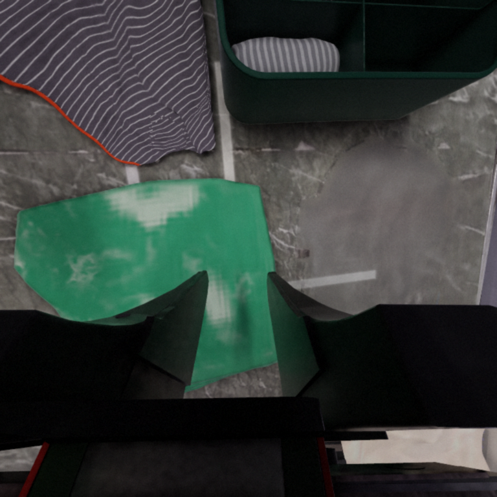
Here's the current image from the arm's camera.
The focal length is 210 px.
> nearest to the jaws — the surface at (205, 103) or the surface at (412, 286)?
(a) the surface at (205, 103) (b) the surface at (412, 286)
a
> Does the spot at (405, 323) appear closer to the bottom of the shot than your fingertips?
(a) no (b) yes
b
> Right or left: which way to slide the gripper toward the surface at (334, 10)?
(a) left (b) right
b
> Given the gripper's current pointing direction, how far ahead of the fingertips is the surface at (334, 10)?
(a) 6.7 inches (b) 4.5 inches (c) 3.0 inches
a
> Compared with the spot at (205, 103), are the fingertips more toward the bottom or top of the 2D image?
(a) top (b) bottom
b
